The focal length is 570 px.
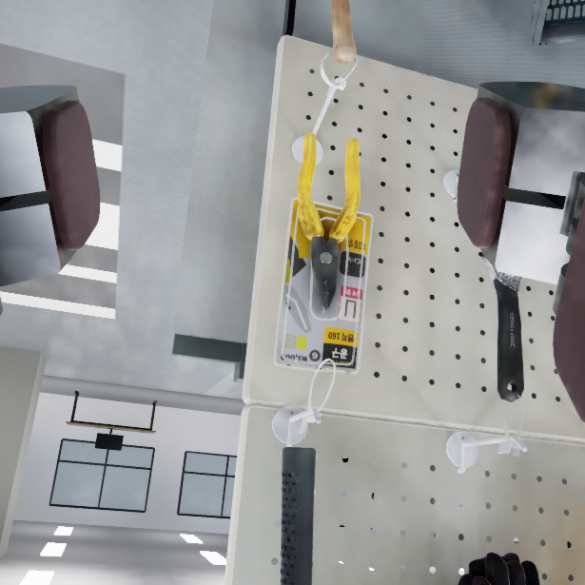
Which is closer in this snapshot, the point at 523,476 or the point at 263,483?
the point at 263,483

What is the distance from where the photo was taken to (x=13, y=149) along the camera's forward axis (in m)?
0.107

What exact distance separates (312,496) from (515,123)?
13.78 inches

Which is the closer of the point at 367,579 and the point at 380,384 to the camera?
the point at 367,579

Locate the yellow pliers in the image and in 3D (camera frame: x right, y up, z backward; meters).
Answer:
[313,249], at (0.017, 0.034, -0.461)

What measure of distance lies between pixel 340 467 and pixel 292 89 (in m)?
0.384

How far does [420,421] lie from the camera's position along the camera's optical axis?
54.5 centimetres

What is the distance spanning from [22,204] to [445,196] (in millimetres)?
566

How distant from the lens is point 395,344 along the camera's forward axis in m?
0.559

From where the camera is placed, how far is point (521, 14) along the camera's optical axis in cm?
80.0

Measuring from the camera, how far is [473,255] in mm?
616

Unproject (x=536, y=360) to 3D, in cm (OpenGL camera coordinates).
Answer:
(25.3, -7.1, -60.2)

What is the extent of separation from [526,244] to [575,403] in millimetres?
48

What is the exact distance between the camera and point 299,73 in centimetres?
61.6

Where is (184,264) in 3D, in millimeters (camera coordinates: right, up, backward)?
(-106, 27, -556)

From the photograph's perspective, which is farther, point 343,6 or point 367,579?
point 343,6

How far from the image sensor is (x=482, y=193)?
4.85 inches

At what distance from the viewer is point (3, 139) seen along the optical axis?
105 millimetres

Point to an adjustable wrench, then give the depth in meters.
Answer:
(514, 354), 0.490 meters

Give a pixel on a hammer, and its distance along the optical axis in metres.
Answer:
(291, 518), 0.400 metres
